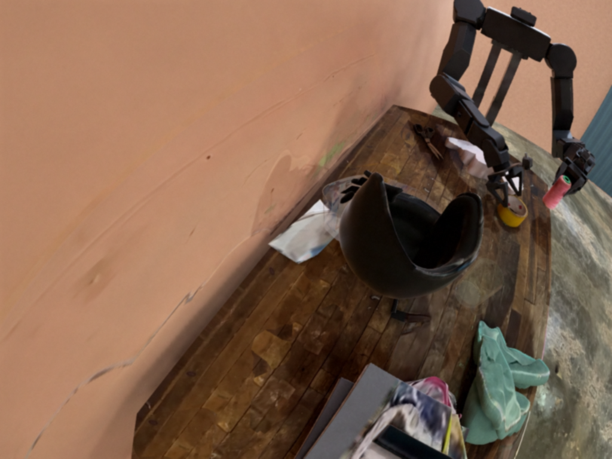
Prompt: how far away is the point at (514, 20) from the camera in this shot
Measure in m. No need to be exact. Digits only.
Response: 0.67

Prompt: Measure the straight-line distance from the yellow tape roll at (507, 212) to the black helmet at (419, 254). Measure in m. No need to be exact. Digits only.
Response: 0.38

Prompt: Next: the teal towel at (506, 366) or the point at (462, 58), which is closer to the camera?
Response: teal towel at (506, 366)

